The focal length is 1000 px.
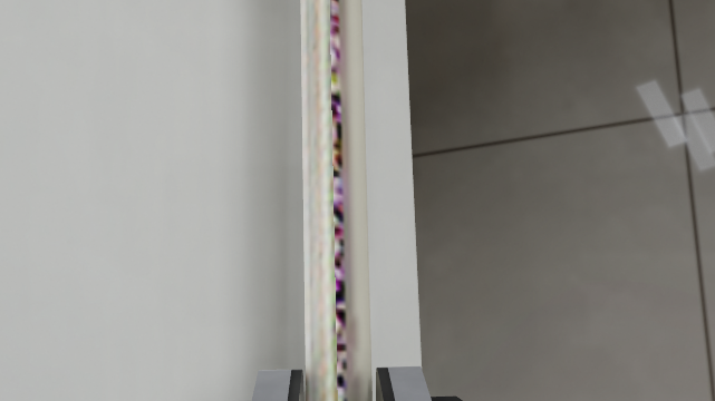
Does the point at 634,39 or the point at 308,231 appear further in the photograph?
the point at 634,39

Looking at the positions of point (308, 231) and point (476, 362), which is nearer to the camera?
point (308, 231)

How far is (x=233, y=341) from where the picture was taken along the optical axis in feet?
0.592

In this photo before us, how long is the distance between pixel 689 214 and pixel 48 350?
2.686 feet

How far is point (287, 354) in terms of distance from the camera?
0.635ft

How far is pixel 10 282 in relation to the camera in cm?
14.1

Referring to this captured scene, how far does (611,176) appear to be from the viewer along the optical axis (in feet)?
3.055

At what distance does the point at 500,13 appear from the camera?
1.015 meters

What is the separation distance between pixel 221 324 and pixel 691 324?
770mm

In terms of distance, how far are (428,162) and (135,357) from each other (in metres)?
0.883

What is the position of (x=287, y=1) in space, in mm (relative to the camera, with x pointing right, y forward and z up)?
(-15, 210, 42)

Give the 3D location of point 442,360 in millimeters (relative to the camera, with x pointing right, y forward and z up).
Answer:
(84, 994, -159)

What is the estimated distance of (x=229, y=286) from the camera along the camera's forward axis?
18.1 centimetres

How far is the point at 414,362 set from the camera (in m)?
0.235

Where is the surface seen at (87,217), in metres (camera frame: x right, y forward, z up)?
(-0.042, 0.154, -0.003)

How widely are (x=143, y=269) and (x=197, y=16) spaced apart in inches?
1.98

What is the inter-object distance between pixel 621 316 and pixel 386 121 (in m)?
0.718

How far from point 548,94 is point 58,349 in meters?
0.870

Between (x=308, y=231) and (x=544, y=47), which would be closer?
(x=308, y=231)

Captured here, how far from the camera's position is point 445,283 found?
1004mm

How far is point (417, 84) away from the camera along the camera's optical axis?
105.4cm
